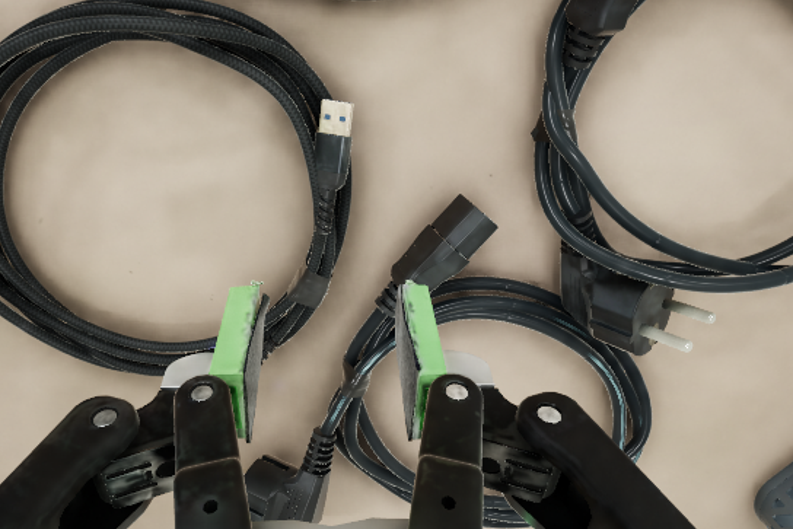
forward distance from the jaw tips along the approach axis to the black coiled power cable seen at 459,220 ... 6.4 cm
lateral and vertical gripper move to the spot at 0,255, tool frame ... 14.2 cm left / 2.1 cm down
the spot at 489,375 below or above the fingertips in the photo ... below
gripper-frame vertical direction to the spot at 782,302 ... down
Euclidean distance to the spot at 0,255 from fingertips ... 16.0 cm
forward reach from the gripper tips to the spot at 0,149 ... 8.4 cm
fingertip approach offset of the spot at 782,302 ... 7.6 cm
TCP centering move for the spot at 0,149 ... 13.5 cm left / 2.2 cm up
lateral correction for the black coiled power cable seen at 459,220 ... right
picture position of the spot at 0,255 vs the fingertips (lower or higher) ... higher
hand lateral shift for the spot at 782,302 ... 22.5 cm right
